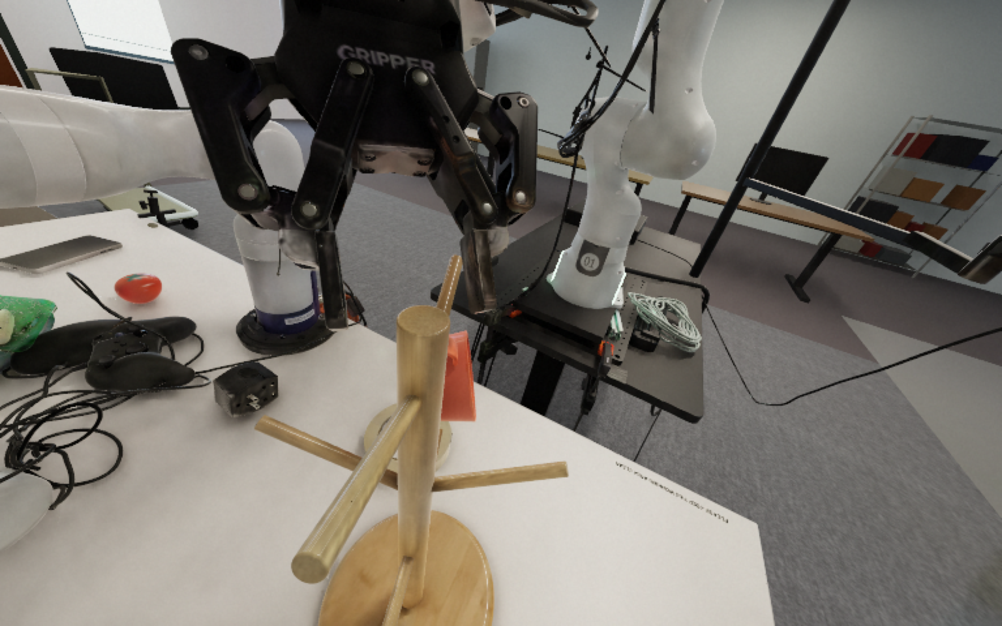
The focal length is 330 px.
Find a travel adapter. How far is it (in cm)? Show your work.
Location: (231, 386)
Edge pixels: (237, 366), (255, 411)
Size in pixels = √((255 − 237)² + (411 − 366)²) = 48 px
Actual size ≈ 6.9 cm
Depth = focal length × actual size / size in pixels = 330 × 6.9 / 48 = 47.4 cm
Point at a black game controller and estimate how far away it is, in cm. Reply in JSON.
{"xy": [124, 357], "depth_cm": 44.9}
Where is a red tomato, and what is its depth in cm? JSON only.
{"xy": [140, 286], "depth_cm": 59.2}
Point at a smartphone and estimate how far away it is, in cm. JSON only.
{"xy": [50, 258], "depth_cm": 66.5}
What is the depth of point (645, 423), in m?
1.562
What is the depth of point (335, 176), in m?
0.125
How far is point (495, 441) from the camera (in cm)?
50.0
